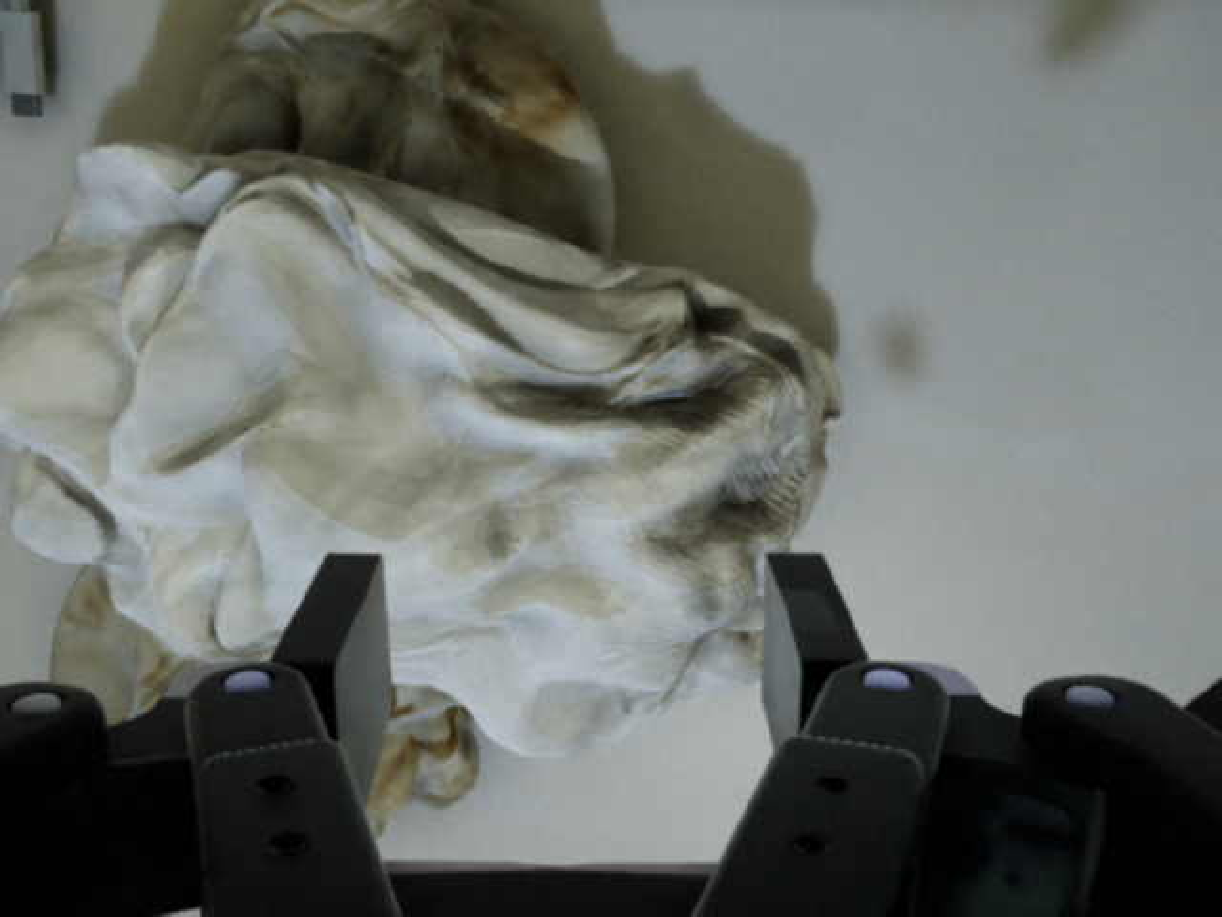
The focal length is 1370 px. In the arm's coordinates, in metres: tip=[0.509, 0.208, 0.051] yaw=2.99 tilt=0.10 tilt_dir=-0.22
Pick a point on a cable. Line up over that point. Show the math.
Cable: at (14, 21)
Spot straight below the gripper: (635, 443)
Offset right in the image: about -0.165 m
Offset up in the image: about 0.086 m
Image right, in the arm's axes = (cos(yaw), sin(yaw)) = (cos(2.99), sin(2.99)) = (-0.989, 0.151)
Image up, in the arm's axes = (-sin(yaw), cos(yaw)) = (-0.151, -0.989)
Move = offset right * image right + offset up * image up = -0.165 * (-0.989, 0.151) + 0.086 * (-0.151, -0.989) = (0.150, -0.110) m
New position = tip + move = (0.509, 0.208) + (0.150, -0.110) = (0.659, 0.098) m
Length of the move = sqrt(0.150^2 + (-0.110)^2) = 0.186 m
Lined up before moving (within 0.02 m)? 0.186 >= 0.02, so no
